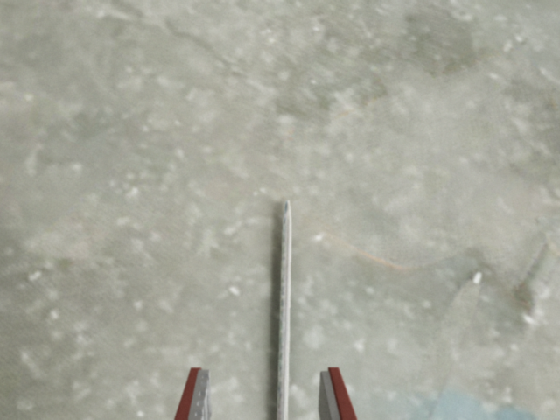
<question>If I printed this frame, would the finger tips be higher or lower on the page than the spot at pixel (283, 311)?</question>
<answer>Lower</answer>
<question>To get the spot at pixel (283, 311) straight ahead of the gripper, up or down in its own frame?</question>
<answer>Down</answer>
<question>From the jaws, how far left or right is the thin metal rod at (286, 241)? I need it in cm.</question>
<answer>1.4 centimetres to the right</answer>
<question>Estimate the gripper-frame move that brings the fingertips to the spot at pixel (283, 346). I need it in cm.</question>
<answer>1.1 centimetres to the right, 3.0 centimetres down, 6.2 centimetres forward</answer>
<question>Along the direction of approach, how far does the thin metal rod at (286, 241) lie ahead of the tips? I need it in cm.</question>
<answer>9.4 centimetres</answer>
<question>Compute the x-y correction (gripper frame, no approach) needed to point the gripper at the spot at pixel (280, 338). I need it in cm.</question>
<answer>1.0 centimetres to the right, 2.7 centimetres down</answer>
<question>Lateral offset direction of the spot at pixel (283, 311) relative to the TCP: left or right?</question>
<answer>Right</answer>
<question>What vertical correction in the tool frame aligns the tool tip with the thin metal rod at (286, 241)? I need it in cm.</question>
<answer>1.8 centimetres up</answer>
